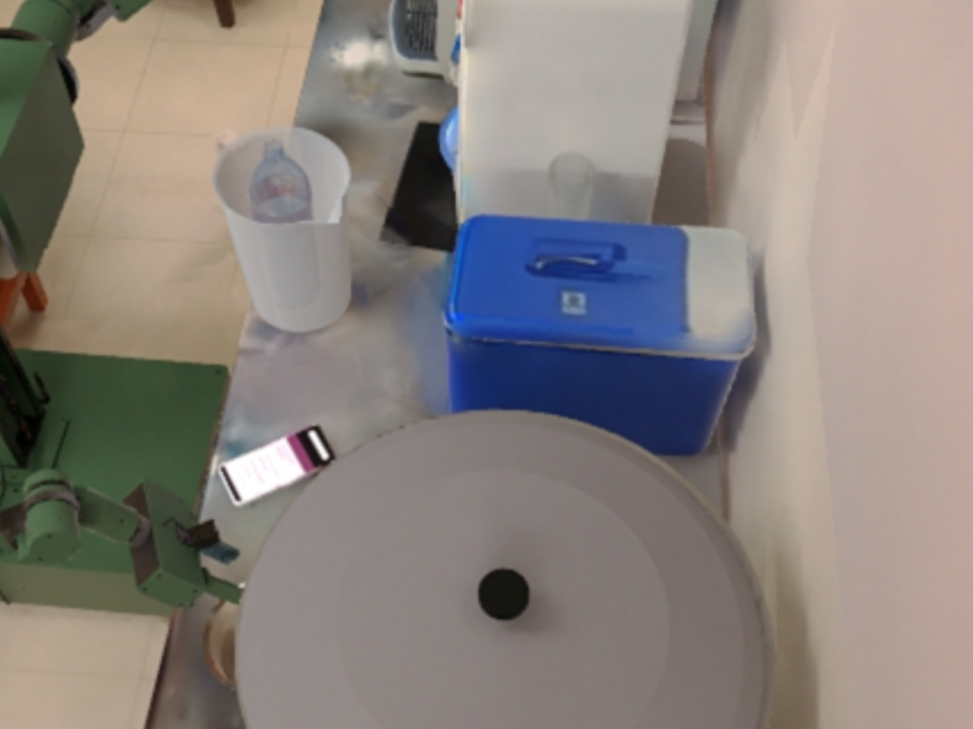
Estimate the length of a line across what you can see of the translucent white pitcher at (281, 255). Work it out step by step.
Actual size ≈ 31.5 cm
Opposite edges: (281, 125), (281, 330)
Apparent size = 330 - 125 = 205 px
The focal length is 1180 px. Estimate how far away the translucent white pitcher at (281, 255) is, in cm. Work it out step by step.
Distance from the camera = focal length · actual size / apparent size = 1180 · 31.5 / 205 = 181.3 cm
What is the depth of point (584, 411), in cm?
164.8
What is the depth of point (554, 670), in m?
1.087
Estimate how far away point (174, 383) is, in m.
2.518
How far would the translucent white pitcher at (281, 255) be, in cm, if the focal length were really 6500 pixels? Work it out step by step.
Distance from the camera = focal length · actual size / apparent size = 6500 · 31.5 / 205 = 998.8 cm
